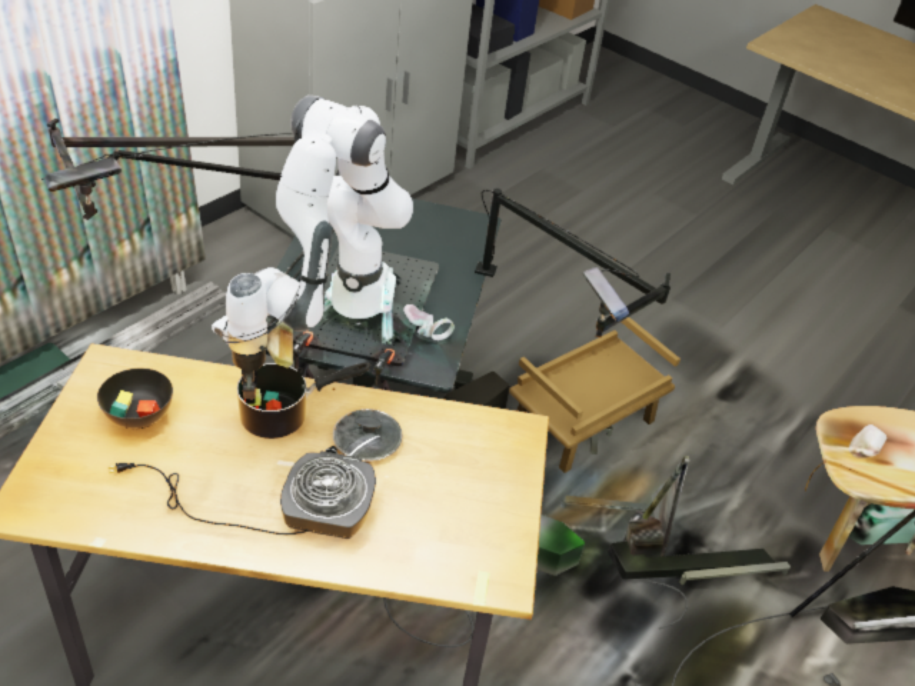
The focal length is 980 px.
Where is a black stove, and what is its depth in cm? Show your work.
Location: (330, 482)
Opposite edges: (286, 481), (373, 499)
Size in the image = sqrt((373 - 286)^2 + (499 - 481)^2) = 89 px
Real size: about 20.1 cm
Distance = focal length * real size / size in the image = 980 * 20.1 / 89 = 221.3 cm
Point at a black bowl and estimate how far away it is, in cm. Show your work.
Location: (150, 380)
Opposite edges: (97, 398), (172, 398)
Size in the image = 172 - 97 = 75 px
Real size: about 17.1 cm
Distance = focal length * real size / size in the image = 980 * 17.1 / 75 = 223.4 cm
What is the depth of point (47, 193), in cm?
312.6
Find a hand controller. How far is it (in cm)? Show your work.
Location: (426, 320)
Opposite edges: (406, 315), (451, 333)
Size in the image = sqrt((451 - 406)^2 + (333 - 315)^2) = 48 px
Real size: about 13.5 cm
Distance = focal length * real size / size in the image = 980 * 13.5 / 48 = 275.6 cm
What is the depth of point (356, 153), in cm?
212.4
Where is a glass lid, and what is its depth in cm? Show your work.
Location: (372, 433)
Opposite edges: (333, 435), (402, 435)
Size in the image = 402 - 333 = 69 px
Real size: about 16.9 cm
Distance = focal length * real size / size in the image = 980 * 16.9 / 69 = 240.0 cm
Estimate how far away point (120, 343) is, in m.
3.461
